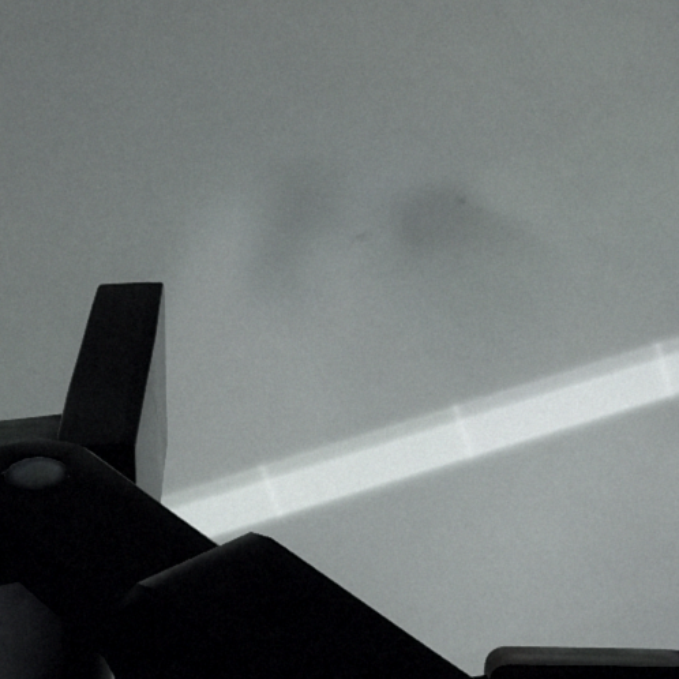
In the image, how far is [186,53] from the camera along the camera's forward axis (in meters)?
0.245

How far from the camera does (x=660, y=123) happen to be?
25.6 centimetres

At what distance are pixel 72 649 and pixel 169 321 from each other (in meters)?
0.153

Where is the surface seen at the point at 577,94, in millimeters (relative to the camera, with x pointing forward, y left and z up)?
(253, -43, 44)

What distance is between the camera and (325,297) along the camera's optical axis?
26.5 cm

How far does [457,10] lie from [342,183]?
0.037 m

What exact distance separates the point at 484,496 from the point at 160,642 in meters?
0.198

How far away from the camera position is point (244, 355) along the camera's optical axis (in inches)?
10.59

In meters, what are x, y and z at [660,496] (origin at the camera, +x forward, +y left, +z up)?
(0.287, -0.065, -0.032)

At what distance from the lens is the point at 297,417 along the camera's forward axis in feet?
0.902

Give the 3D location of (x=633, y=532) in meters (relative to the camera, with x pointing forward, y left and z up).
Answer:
(0.290, -0.060, -0.040)

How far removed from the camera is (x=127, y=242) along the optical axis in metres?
0.258

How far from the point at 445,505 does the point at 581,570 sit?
0.033m

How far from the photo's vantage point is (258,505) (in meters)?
0.282

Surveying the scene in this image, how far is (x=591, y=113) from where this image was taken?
25.4 centimetres

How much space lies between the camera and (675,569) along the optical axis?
0.294m
